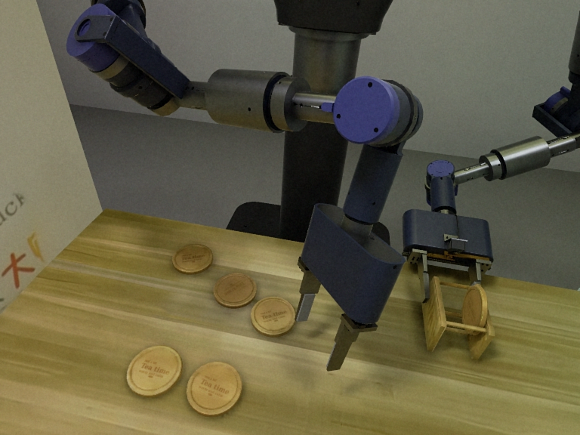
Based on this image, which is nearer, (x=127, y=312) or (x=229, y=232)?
(x=127, y=312)

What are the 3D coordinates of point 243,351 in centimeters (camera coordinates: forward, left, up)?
(57.3, 7.1, -20.6)

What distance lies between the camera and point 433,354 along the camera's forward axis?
1.930ft

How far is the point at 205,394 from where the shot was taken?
50.9 cm

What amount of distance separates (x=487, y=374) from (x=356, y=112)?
471 millimetres

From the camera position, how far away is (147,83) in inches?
19.37

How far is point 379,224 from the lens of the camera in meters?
1.374

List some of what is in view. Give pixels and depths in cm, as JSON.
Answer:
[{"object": "light wooden coaster holder", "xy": [479, 340], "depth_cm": 56.9}]

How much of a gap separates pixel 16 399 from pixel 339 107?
1.831 ft

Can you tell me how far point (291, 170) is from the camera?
91.6cm

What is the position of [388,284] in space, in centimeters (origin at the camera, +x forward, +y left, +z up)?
(40.8, -10.8, -7.3)

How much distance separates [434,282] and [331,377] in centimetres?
22.8

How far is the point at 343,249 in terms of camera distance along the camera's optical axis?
443mm

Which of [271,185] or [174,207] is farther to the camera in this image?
[271,185]

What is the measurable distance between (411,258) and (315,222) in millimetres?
274

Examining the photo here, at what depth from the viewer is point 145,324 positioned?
599 millimetres

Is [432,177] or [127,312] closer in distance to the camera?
[127,312]

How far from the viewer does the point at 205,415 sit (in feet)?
1.613
